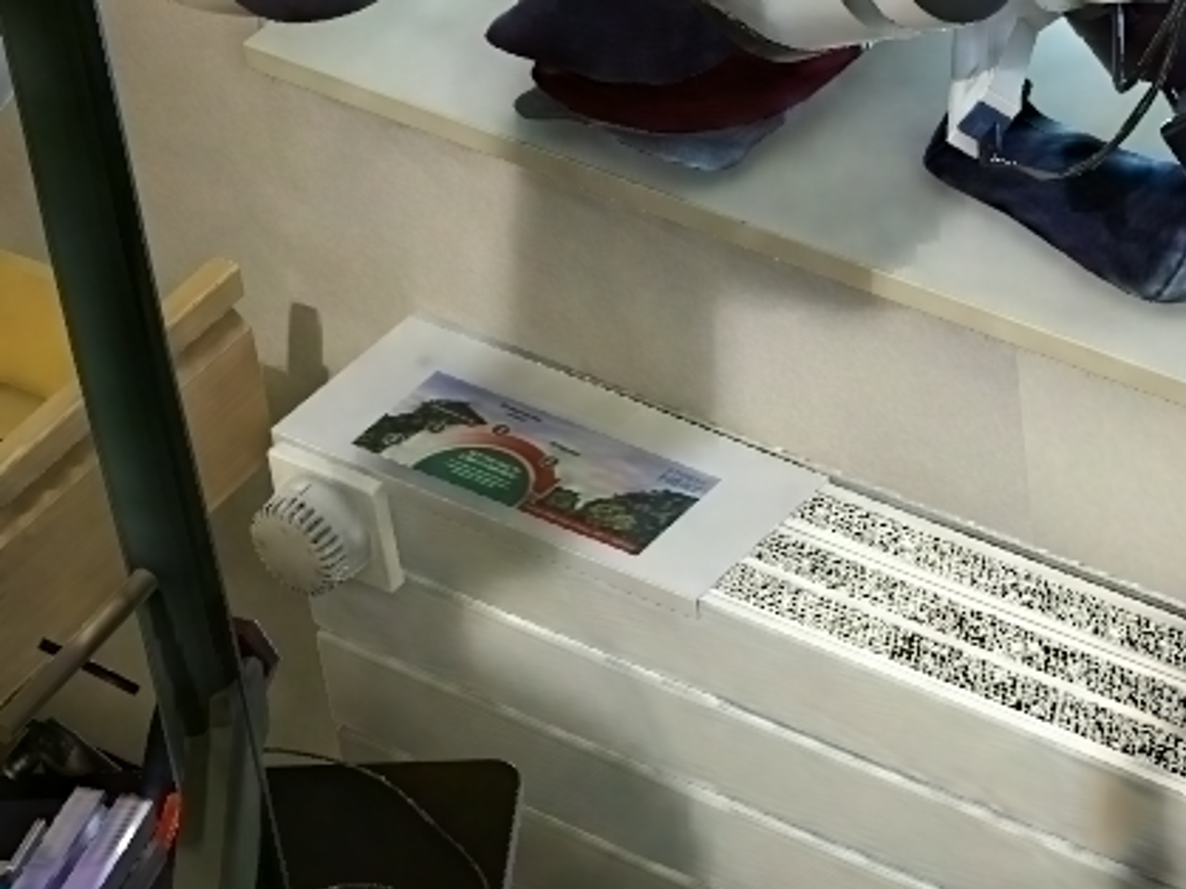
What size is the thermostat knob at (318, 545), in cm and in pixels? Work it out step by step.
Actual size ~ 6.3 cm
Opposite edges: (271, 498), (350, 577)
Size in the image = sqrt((350 - 271)**2 + (577 - 498)**2) = 112 px
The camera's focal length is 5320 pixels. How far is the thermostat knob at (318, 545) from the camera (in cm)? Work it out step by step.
Distance = focal length * actual size / size in the image = 5320 * 6.3 / 112 = 299.2 cm
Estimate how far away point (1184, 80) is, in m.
2.66
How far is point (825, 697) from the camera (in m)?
2.83
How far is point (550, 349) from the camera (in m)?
3.02
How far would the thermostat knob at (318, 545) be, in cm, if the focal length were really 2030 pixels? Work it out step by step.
Distance = focal length * actual size / size in the image = 2030 * 6.3 / 112 = 114.2 cm
